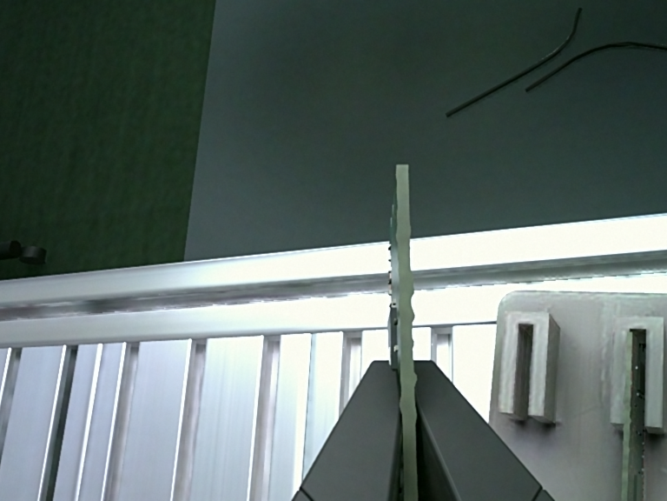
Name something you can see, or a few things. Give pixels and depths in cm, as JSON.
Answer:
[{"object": "ram stick", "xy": [395, 357], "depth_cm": 10.9}]

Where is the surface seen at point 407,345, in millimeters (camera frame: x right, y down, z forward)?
(10, 13, 98)

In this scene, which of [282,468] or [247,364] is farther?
[247,364]

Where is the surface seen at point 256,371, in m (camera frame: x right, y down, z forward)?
(-0.034, 0.054, 0.325)

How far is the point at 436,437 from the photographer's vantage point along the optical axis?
91 mm

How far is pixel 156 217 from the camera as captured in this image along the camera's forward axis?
4.987ft

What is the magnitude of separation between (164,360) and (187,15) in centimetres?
147.2

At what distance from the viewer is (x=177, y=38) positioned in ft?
5.451

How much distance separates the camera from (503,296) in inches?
10.97

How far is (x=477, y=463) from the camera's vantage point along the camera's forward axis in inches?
3.38

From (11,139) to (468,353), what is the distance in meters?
1.775

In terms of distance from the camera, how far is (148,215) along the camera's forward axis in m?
1.532

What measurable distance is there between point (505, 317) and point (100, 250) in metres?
1.426

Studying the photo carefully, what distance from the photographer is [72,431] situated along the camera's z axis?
0.361m

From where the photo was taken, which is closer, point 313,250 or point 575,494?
point 575,494

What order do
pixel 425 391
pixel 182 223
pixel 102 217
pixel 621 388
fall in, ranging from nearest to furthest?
pixel 425 391, pixel 621 388, pixel 182 223, pixel 102 217

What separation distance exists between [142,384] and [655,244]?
238 millimetres

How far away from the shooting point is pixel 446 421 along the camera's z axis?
3.73 inches
